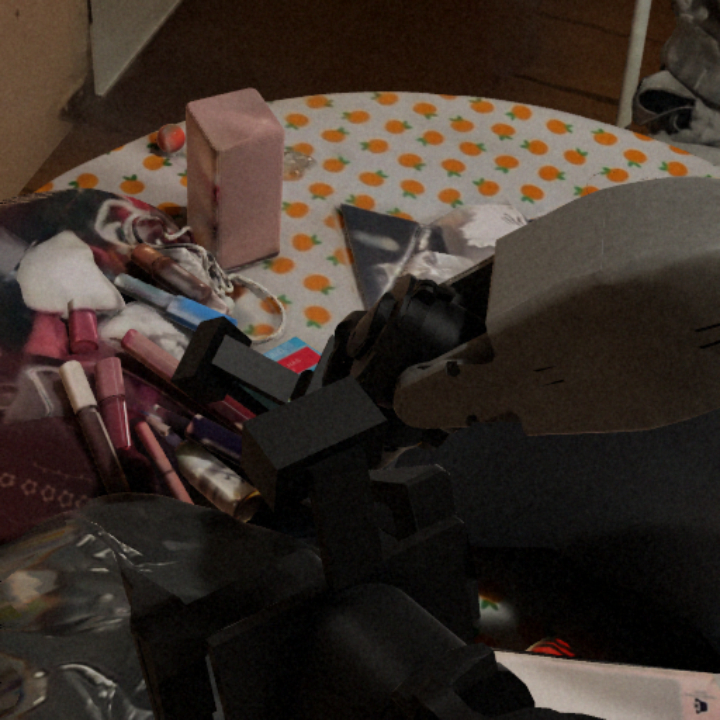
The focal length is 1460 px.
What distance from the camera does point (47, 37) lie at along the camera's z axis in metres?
2.213

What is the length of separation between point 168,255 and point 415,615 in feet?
1.837

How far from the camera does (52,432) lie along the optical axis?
2.958 feet

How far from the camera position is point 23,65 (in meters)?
2.167

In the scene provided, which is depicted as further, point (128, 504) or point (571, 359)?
point (128, 504)

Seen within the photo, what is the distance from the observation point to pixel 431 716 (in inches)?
18.11

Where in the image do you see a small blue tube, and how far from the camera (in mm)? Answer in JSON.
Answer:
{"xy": [121, 283], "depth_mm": 979}

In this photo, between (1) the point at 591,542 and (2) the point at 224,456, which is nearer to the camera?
(1) the point at 591,542

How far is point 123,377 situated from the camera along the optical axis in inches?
36.89

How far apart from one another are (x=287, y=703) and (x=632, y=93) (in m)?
1.333

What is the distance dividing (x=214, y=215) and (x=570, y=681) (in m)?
0.431

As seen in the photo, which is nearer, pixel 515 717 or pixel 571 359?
pixel 515 717

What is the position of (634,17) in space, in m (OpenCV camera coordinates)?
(0.317, -0.394, 1.681)

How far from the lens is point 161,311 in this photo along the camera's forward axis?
38.30 inches

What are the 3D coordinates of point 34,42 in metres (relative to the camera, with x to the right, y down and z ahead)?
(-0.486, -0.474, 2.179)

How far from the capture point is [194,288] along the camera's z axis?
0.978m

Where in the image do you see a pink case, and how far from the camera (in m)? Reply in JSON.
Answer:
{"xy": [228, 156], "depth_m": 0.989}

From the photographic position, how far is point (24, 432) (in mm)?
897

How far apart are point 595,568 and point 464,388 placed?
0.649 ft
